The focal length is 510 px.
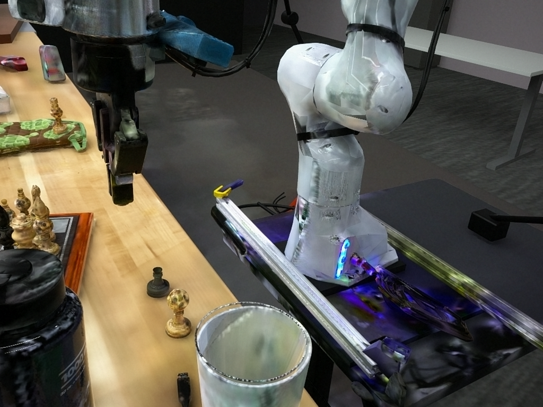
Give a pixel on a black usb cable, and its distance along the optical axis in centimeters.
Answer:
[184, 389], 52.9 centimeters

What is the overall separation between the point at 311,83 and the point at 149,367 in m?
0.47

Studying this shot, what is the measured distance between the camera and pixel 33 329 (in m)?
0.35

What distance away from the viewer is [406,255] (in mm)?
1027

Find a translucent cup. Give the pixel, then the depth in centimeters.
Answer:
[250,355], 49.8 centimeters

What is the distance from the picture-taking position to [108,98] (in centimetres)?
48.1

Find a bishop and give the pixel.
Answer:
(42, 222)

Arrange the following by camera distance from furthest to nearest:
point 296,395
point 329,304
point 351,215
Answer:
point 351,215, point 329,304, point 296,395

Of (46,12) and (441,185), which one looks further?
(441,185)

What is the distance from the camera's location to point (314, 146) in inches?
32.99

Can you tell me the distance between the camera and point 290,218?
1.14 metres

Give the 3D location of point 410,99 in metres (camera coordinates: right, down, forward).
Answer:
(0.200, -0.151, 0.739)

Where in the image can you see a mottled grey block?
(52, 71)

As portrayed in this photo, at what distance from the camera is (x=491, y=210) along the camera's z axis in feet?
4.15

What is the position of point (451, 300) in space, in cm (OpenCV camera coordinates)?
(32.0, 17.3, 90.9)

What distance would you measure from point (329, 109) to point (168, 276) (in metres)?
0.34

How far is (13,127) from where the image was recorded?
1.12 m

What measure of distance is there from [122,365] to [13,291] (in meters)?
0.25

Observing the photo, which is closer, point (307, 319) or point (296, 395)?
point (296, 395)

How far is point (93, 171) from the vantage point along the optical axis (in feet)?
3.29

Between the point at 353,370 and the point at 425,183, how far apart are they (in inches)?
29.52
